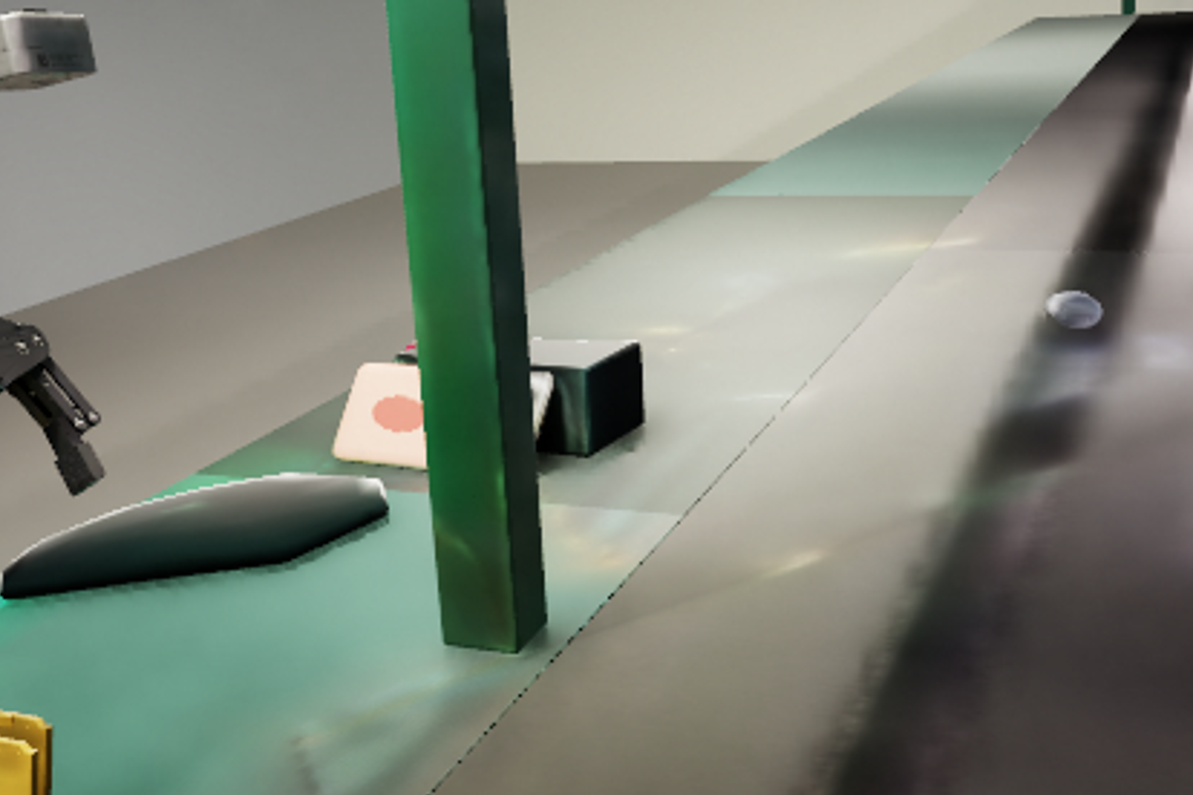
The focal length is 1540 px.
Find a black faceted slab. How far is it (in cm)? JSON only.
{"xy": [180, 534], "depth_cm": 101.3}
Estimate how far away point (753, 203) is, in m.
2.30
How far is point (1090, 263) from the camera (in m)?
1.75
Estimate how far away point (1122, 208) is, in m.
2.06
